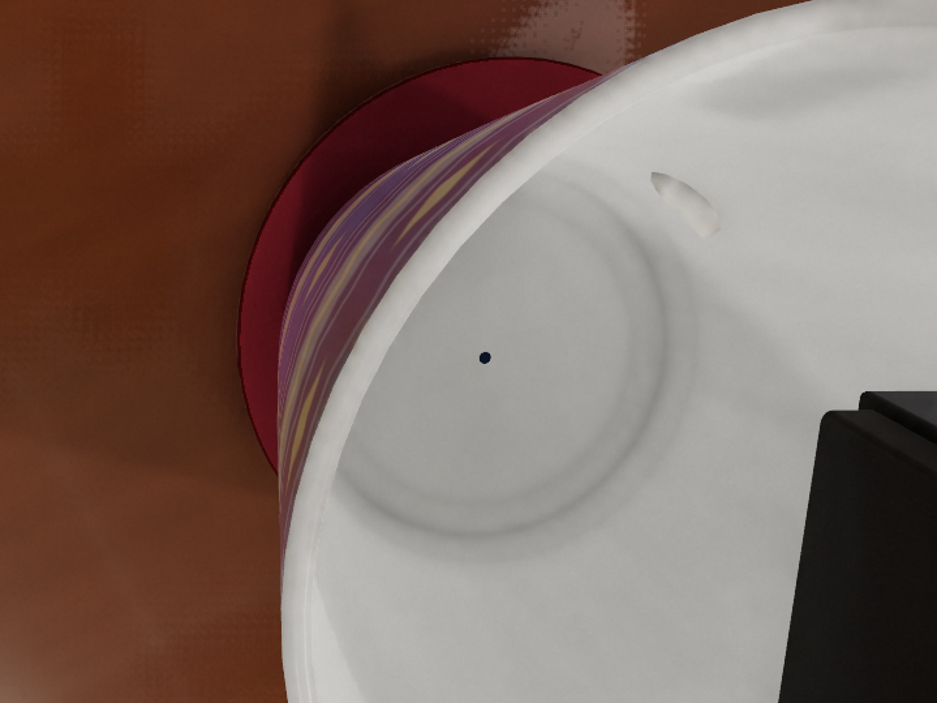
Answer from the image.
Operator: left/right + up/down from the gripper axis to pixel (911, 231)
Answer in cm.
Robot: It's 7.3 cm right and 1.7 cm up.
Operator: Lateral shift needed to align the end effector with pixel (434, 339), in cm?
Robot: Close to 2.7 cm right.
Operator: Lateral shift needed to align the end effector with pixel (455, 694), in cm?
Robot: Close to 2.4 cm right.
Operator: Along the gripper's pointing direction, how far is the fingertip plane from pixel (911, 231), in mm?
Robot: 63 mm along the approach axis.
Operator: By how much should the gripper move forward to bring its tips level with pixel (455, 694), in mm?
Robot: It's 66 mm.
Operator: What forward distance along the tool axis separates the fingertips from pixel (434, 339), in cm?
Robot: It's 11.7 cm.
